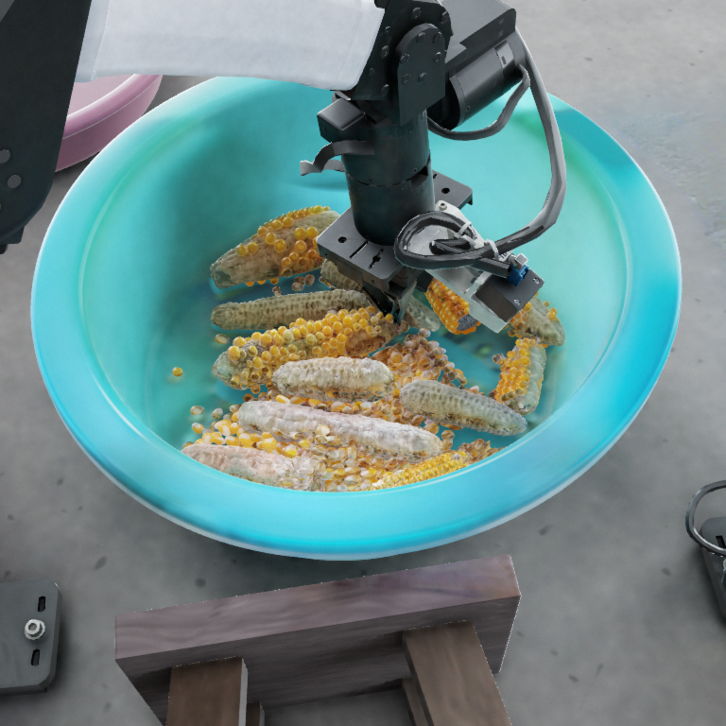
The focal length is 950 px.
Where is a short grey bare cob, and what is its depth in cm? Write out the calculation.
Location: (485, 416)
Endpoints: (399, 390), (525, 428)
Span in pixels = sqrt((525 - 399)^2 + (428 - 390)^2) = 132 px
Real span: about 9.2 cm
Distance = focal length * real span / span in pixels = 950 * 9.2 / 132 = 66.2 cm
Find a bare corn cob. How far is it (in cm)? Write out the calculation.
Location: (339, 388)
Endpoints: (272, 376), (395, 382)
Span in pixels = sqrt((395 - 272)^2 + (382 - 376)^2) = 123 px
Real span: about 9.0 cm
Distance = focal length * real span / span in pixels = 950 * 9.0 / 123 = 69.5 cm
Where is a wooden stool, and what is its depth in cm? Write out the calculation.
Location: (462, 607)
Endpoints: (114, 639), (508, 639)
Span in pixels = 508 - 114 = 394 px
Real span: about 22.1 cm
Distance = focal length * real span / span in pixels = 950 * 22.1 / 394 = 53.3 cm
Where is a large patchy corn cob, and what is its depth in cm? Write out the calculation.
Location: (316, 337)
Endpoints: (216, 374), (394, 319)
Span in pixels = sqrt((394 - 216)^2 + (374 - 319)^2) = 186 px
Real span: about 13.9 cm
Distance = focal length * real span / span in pixels = 950 * 13.9 / 186 = 71.0 cm
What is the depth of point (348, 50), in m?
0.484
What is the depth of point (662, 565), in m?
0.637
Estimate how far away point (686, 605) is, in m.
0.621
